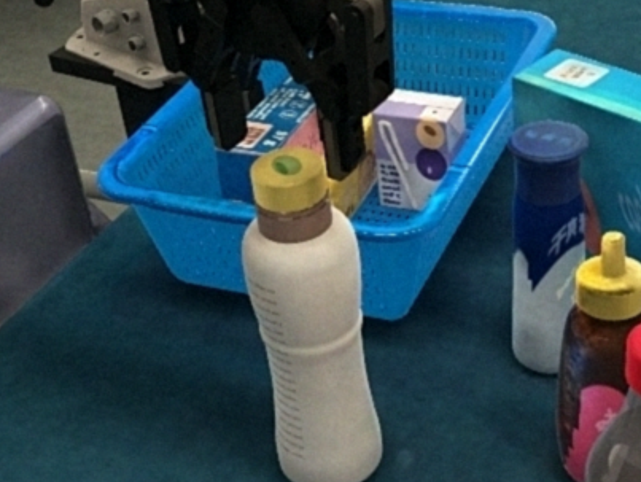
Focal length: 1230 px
**Estimate depth: the white drink bottle located at (301, 274).**
665 millimeters.

**Which of point (505, 156) and point (264, 50) is the camera farther from?**
Point (505, 156).

**Can you tell how far point (376, 212) is from the camera?**
1007 millimeters.

